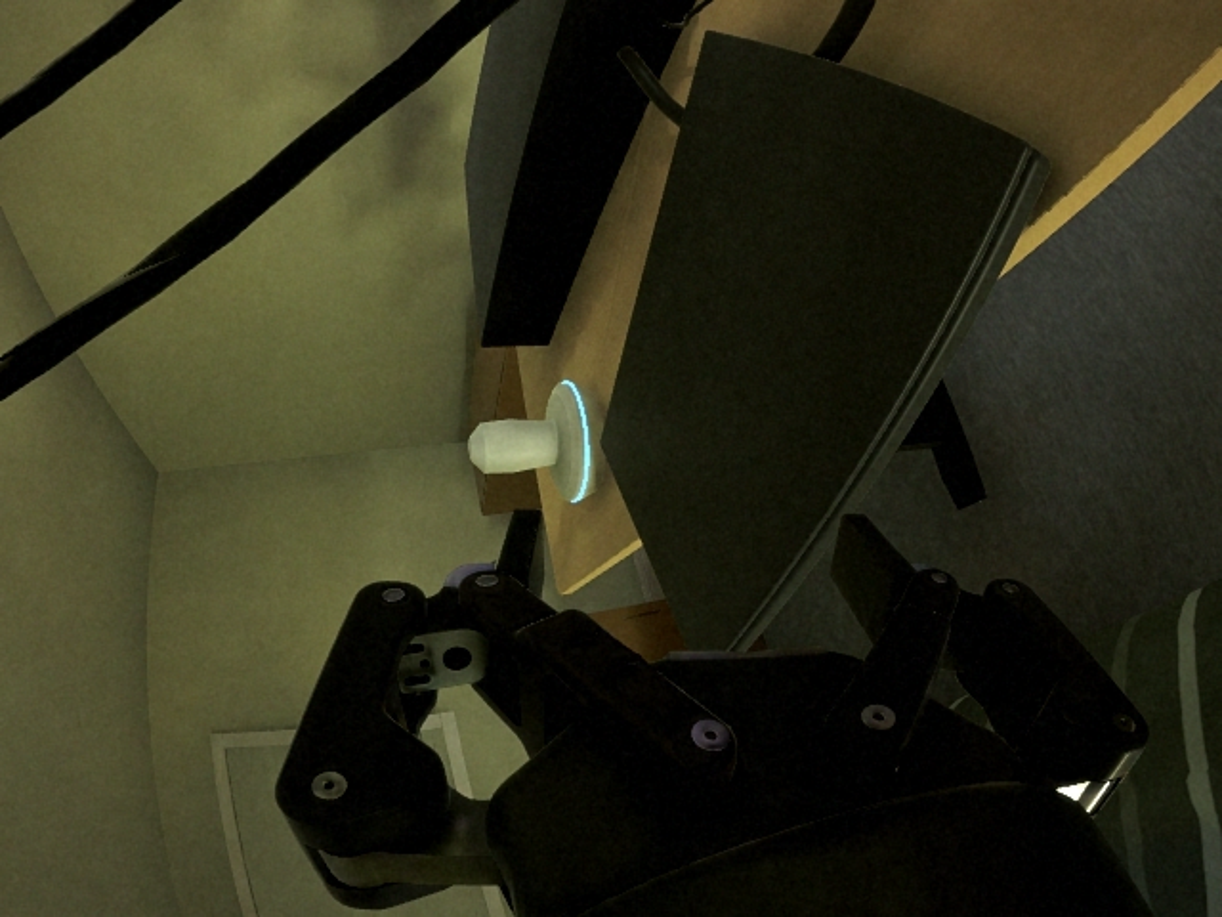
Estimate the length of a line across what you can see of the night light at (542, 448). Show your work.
True size ≈ 9.1 cm
Opposite edges: (528, 420), (569, 500)
Size in the image = √((569 - 528)² + (500 - 420)²) = 90 px
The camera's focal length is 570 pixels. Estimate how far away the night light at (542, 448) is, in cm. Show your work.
Distance from the camera = focal length · true size / size in the image = 570 · 9.1 / 90 = 57.6 cm
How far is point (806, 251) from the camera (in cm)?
22.4
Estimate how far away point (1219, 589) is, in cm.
44.0
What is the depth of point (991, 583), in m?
0.109
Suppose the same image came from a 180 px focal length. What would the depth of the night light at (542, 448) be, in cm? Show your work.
Distance from the camera = focal length · true size / size in the image = 180 · 9.1 / 90 = 18.2 cm
